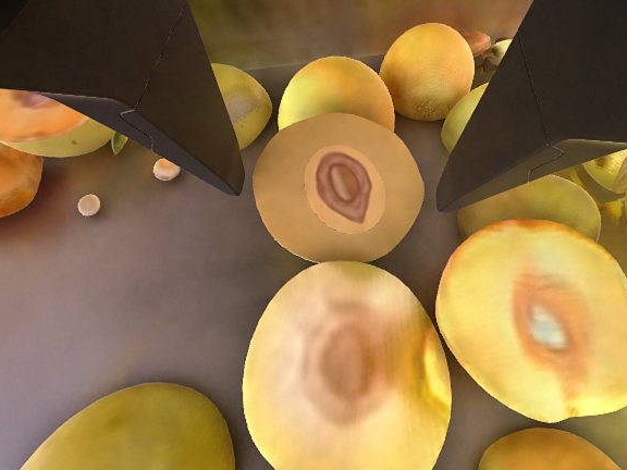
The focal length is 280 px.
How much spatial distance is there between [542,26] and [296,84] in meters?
0.100

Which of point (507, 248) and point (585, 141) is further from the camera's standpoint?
point (507, 248)

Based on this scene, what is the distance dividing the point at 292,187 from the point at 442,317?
6.8 centimetres

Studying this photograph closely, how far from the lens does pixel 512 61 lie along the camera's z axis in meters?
0.068

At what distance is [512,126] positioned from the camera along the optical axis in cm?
6.5

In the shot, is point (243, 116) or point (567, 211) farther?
point (243, 116)

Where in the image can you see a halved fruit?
(541, 347)

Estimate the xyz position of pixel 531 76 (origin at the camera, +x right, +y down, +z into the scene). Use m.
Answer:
(0.051, -0.037, 0.060)

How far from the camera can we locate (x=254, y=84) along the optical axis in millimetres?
151

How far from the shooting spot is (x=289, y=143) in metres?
0.109

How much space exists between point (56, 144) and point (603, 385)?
0.218 meters

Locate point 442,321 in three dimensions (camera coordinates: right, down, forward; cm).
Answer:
(4.2, 2.7, 8.5)

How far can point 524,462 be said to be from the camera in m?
0.084

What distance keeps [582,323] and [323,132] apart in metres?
0.111

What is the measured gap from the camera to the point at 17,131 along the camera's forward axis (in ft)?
0.421

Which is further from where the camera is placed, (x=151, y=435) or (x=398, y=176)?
(x=398, y=176)

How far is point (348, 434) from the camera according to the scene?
2.90 inches

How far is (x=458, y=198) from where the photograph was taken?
86mm
